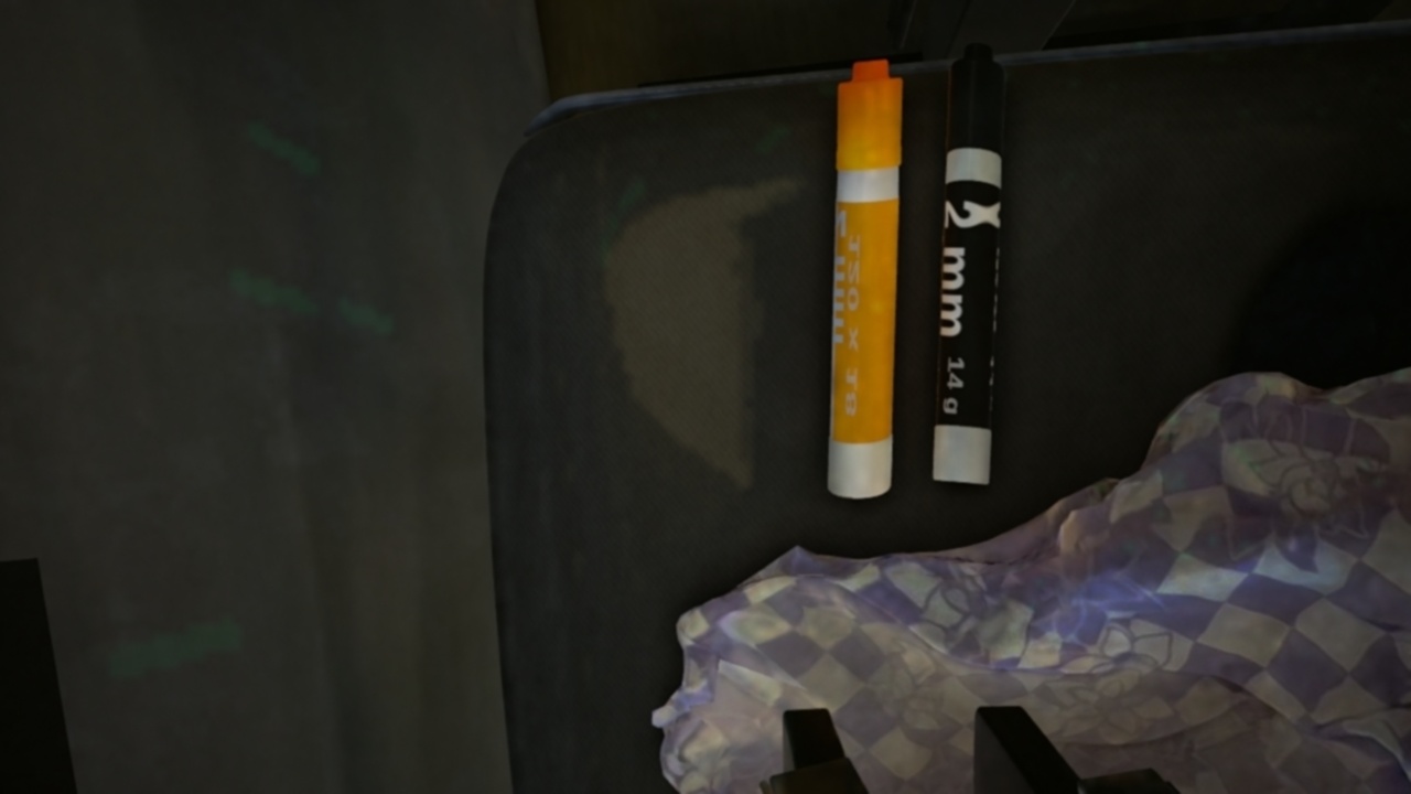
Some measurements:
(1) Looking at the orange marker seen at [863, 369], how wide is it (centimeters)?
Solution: roughly 1.7 centimeters
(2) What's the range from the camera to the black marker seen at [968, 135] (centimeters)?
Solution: About 29.4 centimeters.
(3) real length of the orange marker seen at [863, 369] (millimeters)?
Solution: It's about 94 millimeters long.
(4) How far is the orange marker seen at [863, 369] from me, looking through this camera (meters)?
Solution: It's 0.307 meters away.
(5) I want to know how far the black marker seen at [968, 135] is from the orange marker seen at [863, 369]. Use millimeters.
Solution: My estimate is 71 millimeters.
